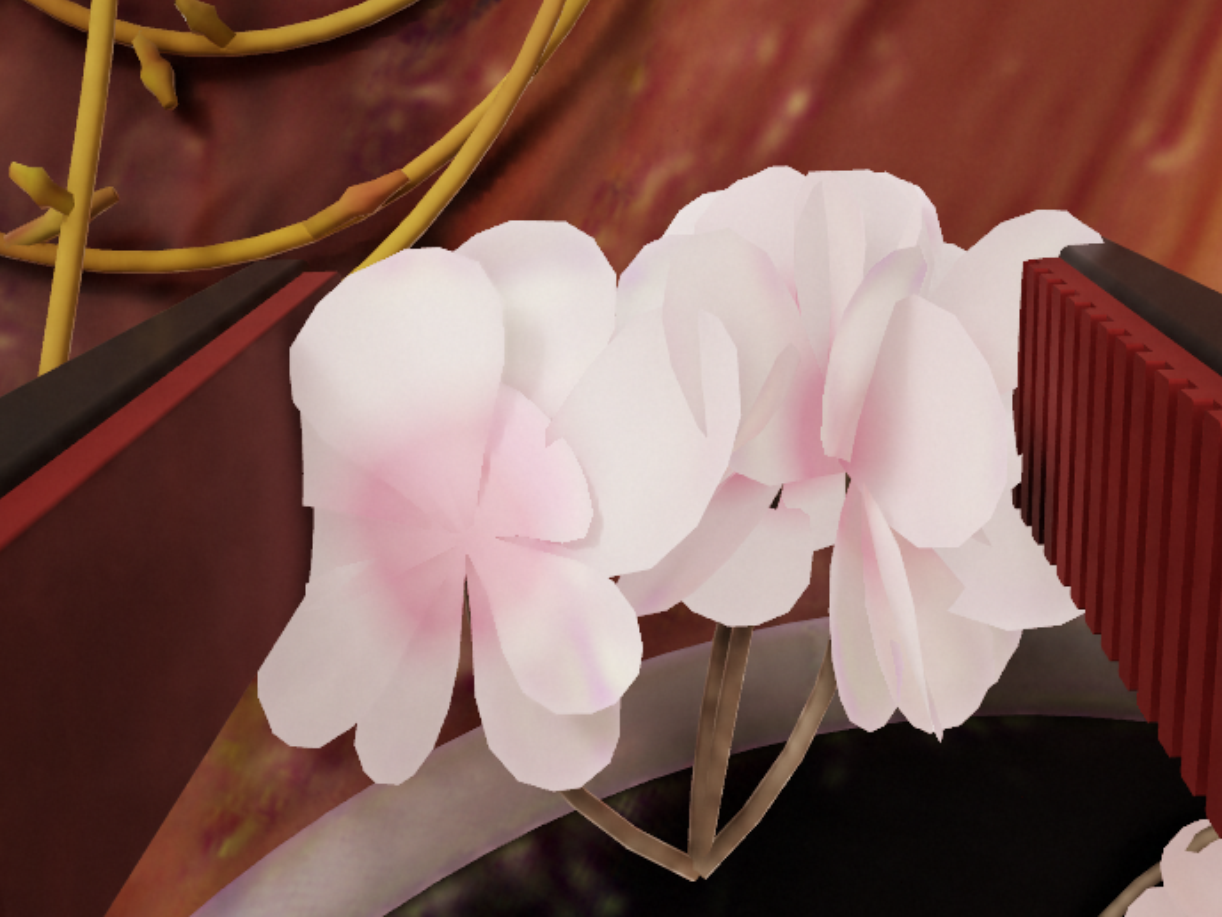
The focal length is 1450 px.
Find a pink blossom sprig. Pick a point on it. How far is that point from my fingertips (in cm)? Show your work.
Where the fingertips would meet: at (675, 371), depth ≈ 12.9 cm
Pink blossom sprig: at (684, 473), depth ≈ 10.3 cm
Forward = object depth - fingertip depth = 10.3 - 12.9 = -2.6 cm
Right of the fingertips ≈ 0.0 cm
Down from the fingertips ≈ 0.8 cm
Straight-line distance = √(forward² + right² + down²) = √((-2.6)² + 0.0² + 0.8²) = 2.7 cm
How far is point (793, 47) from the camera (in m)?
0.20
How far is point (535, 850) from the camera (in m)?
0.18
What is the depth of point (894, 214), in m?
0.12
